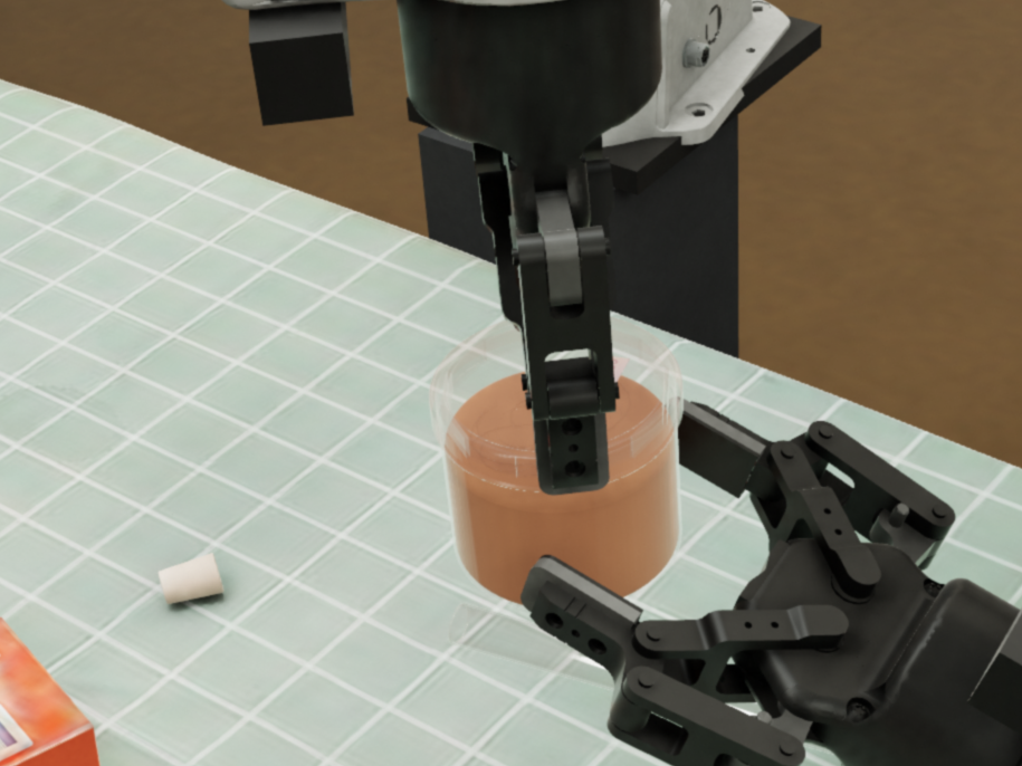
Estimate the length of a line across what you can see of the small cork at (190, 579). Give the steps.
Physical span ≈ 2.7 cm
Edges: (162, 588), (218, 572)
Apparent span = sqrt((218 - 162)^2 + (588 - 572)^2) = 58 px
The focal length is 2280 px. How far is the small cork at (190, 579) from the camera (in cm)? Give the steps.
Distance = focal length * physical span / apparent span = 2280 * 2.7 / 58 = 106.1 cm
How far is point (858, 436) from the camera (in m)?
1.126
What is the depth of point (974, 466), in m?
1.101
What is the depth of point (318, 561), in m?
1.084
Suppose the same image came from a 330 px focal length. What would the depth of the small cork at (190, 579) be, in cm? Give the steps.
Distance = focal length * physical span / apparent span = 330 * 2.7 / 58 = 15.4 cm
